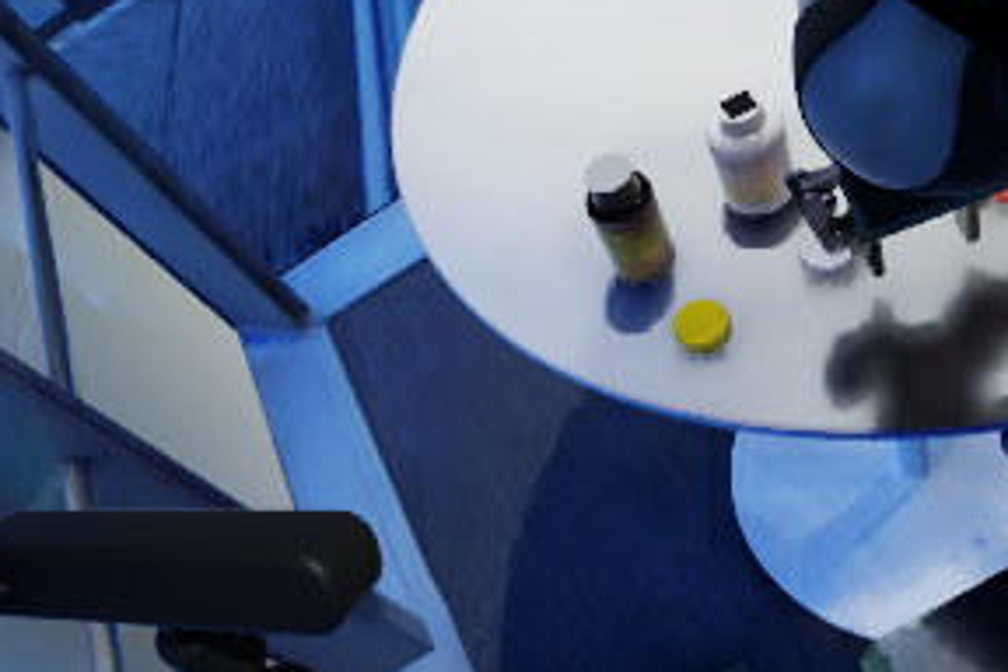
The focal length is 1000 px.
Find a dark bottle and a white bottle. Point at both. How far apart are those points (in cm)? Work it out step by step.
Dark bottle: pixel (635, 250), depth ≈ 73.1 cm
White bottle: pixel (757, 183), depth ≈ 72.8 cm
Offset in the image plane ≈ 10.1 cm
Depth offset = 73.1 - 72.8 = 0.3 cm
Distance = sqrt(offset in the image plane^2 + depth offset^2) = sqrt(10.1^2 + 0.3^2) = 10.1 cm
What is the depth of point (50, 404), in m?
1.093
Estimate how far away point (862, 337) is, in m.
0.673
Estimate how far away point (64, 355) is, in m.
1.258
